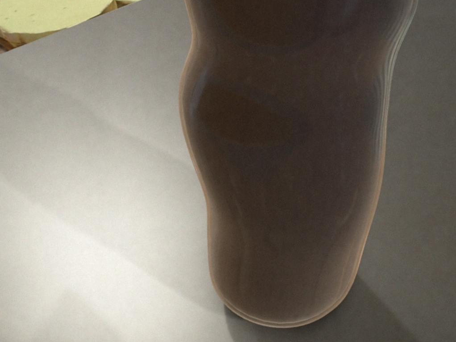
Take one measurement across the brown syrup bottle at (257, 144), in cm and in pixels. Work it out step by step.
Physical span ~ 7.2 cm
Edge pixels: (186, 144), (385, 144)
Apparent span = 385 - 186 = 199 px
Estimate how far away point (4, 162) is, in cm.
38.0
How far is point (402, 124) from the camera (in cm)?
40.8
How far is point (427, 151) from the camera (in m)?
0.386
